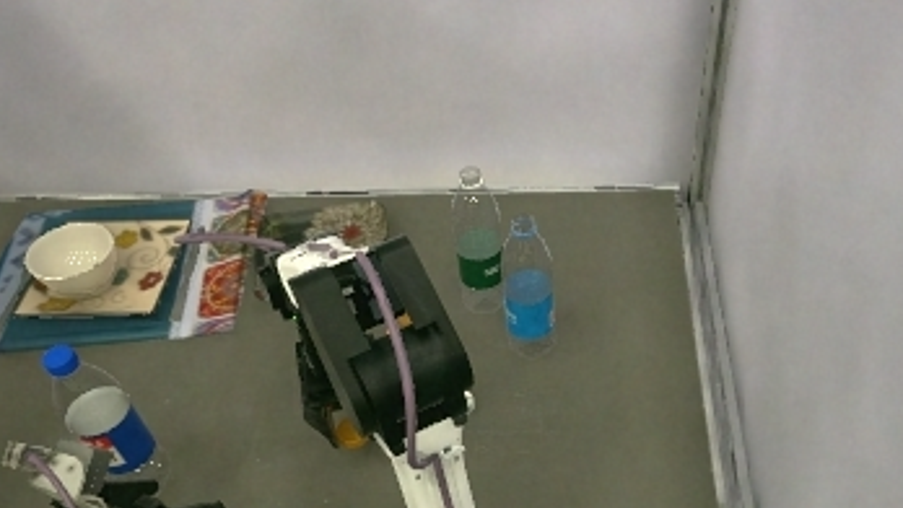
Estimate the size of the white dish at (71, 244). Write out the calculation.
True size ≈ 12.9 cm
Opposite edges: (25, 257), (116, 257)
Size in the image = 116 − 25 = 91 px
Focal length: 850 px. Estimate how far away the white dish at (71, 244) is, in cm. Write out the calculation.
Distance from the camera = focal length × true size ÷ size in the image = 850 × 12.9 ÷ 91 = 120.5 cm
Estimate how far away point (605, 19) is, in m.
1.181
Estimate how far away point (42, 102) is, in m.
1.293
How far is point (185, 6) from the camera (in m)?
1.174
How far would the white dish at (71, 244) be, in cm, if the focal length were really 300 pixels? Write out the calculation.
Distance from the camera = focal length × true size ÷ size in the image = 300 × 12.9 ÷ 91 = 42.5 cm
